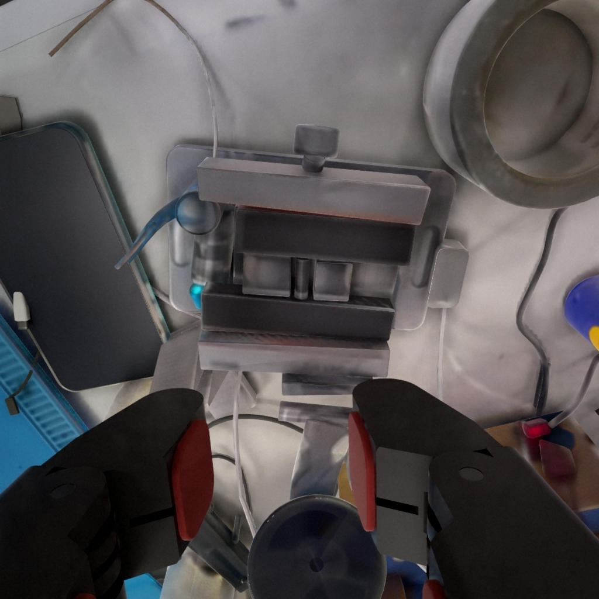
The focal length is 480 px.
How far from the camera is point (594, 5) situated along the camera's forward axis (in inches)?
8.40

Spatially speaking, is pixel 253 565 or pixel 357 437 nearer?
pixel 357 437

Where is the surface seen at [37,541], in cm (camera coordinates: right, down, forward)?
(-5.9, 5.4, 10.8)

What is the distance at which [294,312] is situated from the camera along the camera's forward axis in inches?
9.71

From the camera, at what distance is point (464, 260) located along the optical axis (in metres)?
0.281

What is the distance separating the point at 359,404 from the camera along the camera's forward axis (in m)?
0.166

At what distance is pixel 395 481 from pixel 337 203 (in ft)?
0.395

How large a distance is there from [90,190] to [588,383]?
1.088 feet

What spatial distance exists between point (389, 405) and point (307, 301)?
3.67 inches

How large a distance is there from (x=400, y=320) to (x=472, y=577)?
0.221 metres

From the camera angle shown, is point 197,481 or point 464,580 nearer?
point 464,580

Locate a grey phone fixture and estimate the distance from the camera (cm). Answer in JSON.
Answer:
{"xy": [306, 259], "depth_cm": 23.9}

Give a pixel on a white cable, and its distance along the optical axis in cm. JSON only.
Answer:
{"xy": [23, 316], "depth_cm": 29.5}

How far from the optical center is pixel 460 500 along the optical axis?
114mm

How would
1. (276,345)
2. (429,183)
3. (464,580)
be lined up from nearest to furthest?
1. (464,580)
2. (276,345)
3. (429,183)

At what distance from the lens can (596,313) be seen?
0.908 ft

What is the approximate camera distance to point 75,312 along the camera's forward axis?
0.984ft

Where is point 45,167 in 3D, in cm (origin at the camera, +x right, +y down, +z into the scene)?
(-13.6, -7.1, 25.8)

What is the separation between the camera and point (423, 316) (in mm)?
306
